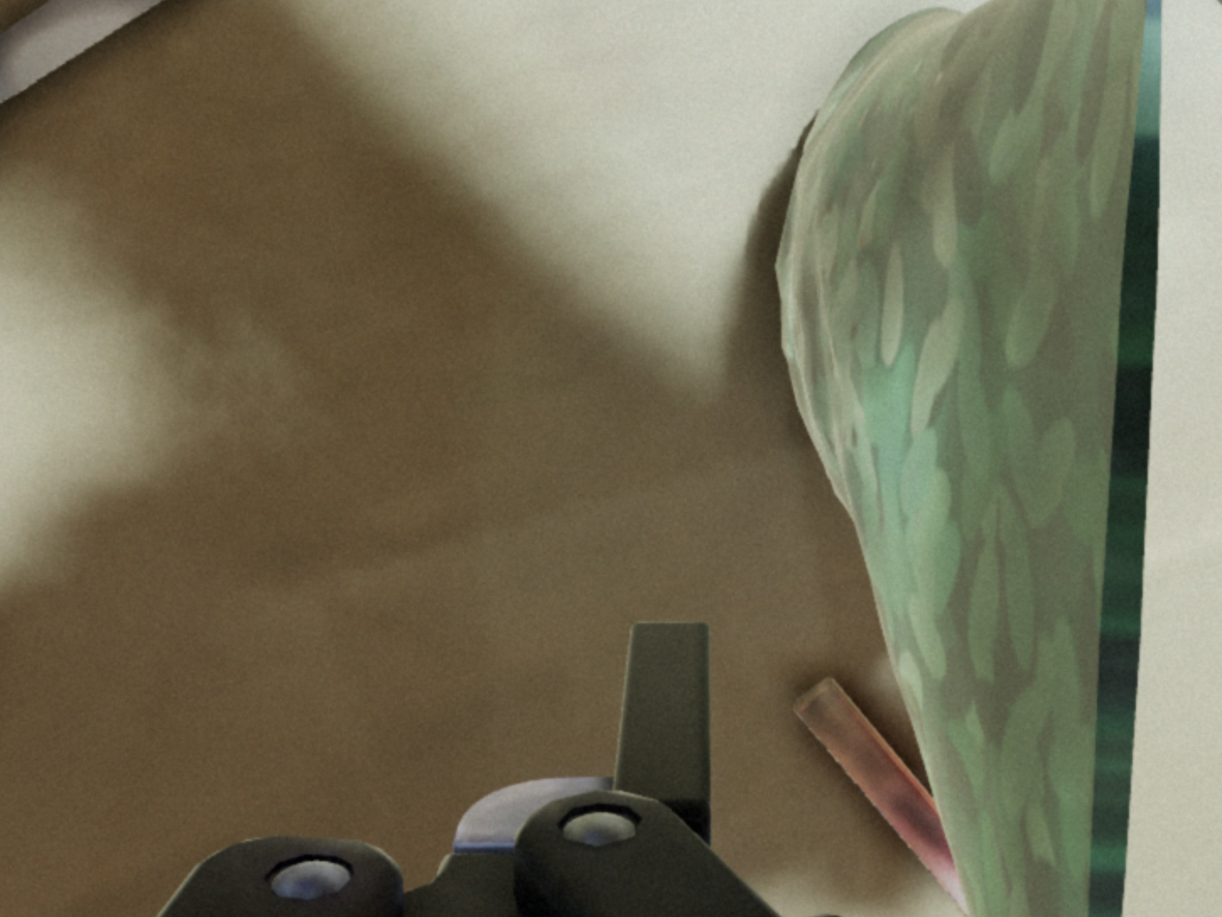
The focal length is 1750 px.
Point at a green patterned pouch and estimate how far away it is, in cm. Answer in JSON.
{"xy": [978, 526], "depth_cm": 22.0}
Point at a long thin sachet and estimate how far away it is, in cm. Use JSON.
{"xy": [915, 823], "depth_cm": 39.5}
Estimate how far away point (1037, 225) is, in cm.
20.2
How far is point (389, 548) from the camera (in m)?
0.388
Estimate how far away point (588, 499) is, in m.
0.385
